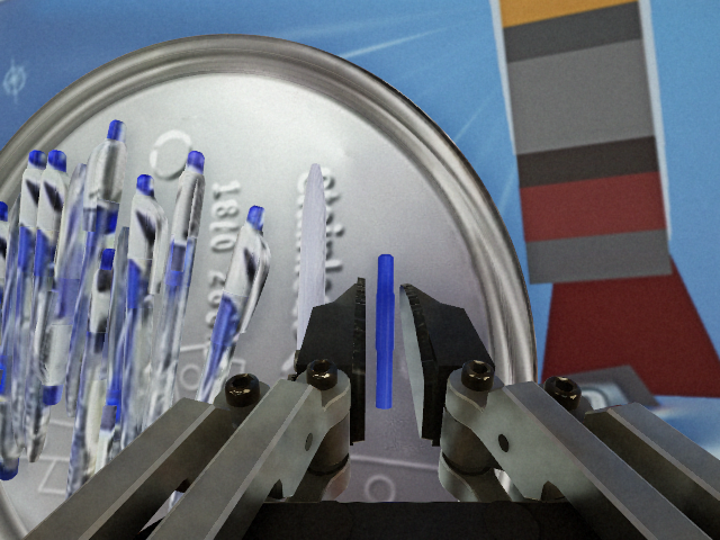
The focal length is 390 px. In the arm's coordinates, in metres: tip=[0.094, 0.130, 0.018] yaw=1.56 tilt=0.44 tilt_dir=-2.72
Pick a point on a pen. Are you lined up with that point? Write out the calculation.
Pen: pixel (48, 217)
Where the gripper would land: (384, 290)
Gap right in the image ≈ -0.143 m
Gap up in the image ≈ 0.029 m
Image right, in the arm's axes = (cos(yaw), sin(yaw)) = (cos(1.56), sin(1.56)) = (0.011, 1.000)
Image up, in the arm's axes = (-sin(yaw), cos(yaw)) = (-1.000, 0.011)
Move = gap right × image right + gap up × image up = -0.143 × (0.011, 1.000) + 0.029 × (-1.000, 0.011) = (-0.031, -0.143) m
Target = tip + move = (0.094, 0.130) + (-0.031, -0.143) = (0.063, -0.013) m
Distance to move = √((-0.031)² + (-0.143)²) = 0.146 m
Lined up (within 0.02 m)? 0.146 ≥ 0.02, so no
